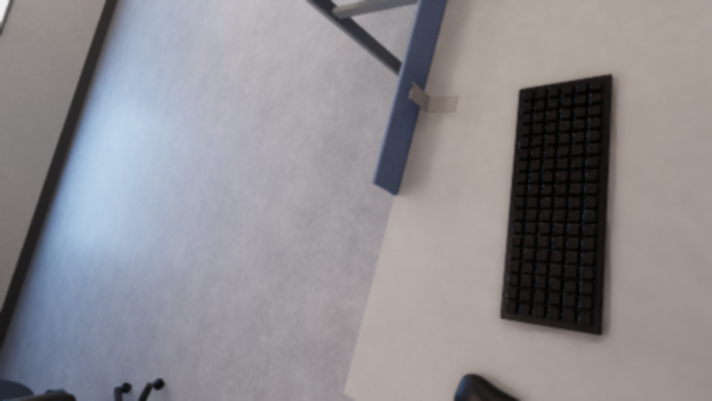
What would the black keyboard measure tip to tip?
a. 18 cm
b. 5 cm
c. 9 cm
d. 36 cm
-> d
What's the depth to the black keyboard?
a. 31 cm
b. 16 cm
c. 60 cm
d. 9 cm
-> c
